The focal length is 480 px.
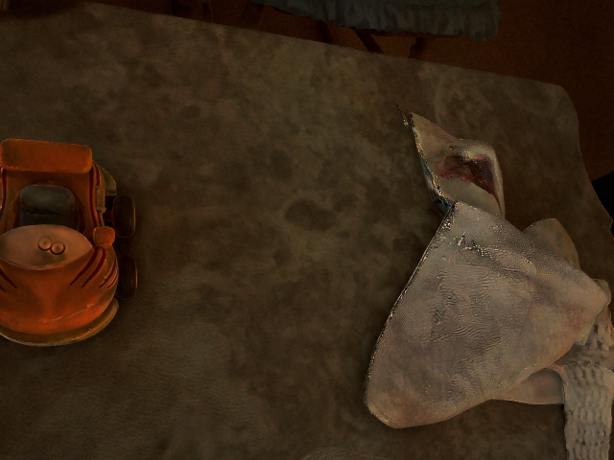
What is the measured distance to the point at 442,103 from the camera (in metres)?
0.50

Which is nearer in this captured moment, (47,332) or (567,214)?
(47,332)

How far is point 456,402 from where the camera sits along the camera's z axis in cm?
34.1

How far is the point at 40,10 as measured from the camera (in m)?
0.38

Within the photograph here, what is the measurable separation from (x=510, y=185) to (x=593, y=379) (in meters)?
0.20

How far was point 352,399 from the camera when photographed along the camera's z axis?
363 mm

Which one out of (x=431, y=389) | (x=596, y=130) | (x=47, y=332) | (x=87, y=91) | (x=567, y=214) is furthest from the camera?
(x=596, y=130)

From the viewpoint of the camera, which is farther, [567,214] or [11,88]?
[567,214]

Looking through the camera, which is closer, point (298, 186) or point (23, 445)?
point (23, 445)

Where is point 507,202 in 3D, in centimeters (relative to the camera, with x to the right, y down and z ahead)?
(20.4, -2.8, 48.2)

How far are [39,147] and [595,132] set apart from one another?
1636 mm

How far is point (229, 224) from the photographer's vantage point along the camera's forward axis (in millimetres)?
374

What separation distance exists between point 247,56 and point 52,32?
157 mm

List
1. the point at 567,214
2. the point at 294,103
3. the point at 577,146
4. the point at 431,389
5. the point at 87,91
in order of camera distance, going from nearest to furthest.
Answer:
the point at 431,389, the point at 87,91, the point at 294,103, the point at 567,214, the point at 577,146

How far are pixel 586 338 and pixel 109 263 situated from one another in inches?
15.52

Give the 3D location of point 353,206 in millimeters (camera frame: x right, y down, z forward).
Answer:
(41, -21, 418)

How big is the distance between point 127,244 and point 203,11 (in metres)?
0.72

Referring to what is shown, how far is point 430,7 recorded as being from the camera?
71.3cm

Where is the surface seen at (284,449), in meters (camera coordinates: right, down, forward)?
(-0.016, 0.155, 0.334)

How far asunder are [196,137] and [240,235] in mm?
89

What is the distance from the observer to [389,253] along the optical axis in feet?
1.36

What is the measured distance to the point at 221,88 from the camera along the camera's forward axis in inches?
16.15

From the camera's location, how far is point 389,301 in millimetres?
400
